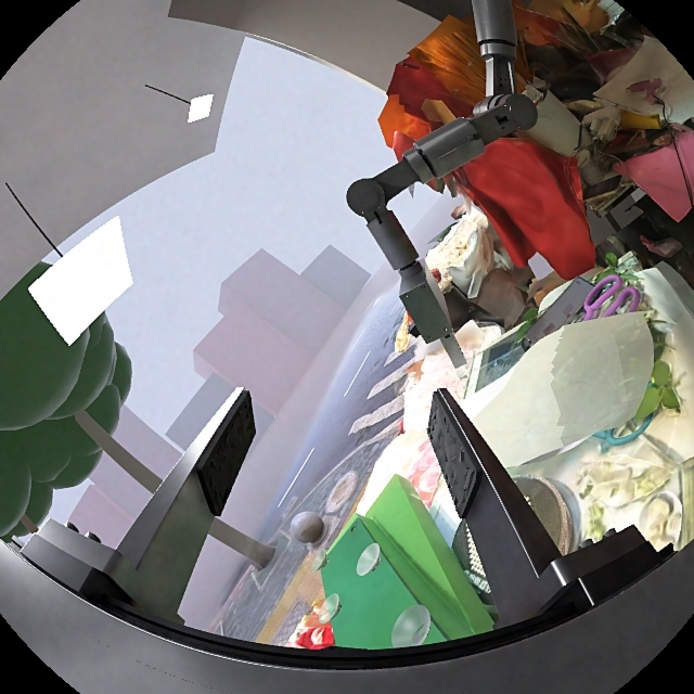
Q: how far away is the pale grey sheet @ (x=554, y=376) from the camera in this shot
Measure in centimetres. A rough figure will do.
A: 27 centimetres
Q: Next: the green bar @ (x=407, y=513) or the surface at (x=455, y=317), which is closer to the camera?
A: The green bar @ (x=407, y=513)
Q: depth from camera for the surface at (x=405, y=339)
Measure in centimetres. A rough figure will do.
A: 138 centimetres
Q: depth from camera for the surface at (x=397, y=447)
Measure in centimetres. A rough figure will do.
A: 84 centimetres
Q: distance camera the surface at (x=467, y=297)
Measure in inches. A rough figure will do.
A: 43 inches
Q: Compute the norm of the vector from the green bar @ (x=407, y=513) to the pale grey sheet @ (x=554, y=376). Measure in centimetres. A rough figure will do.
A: 28 centimetres
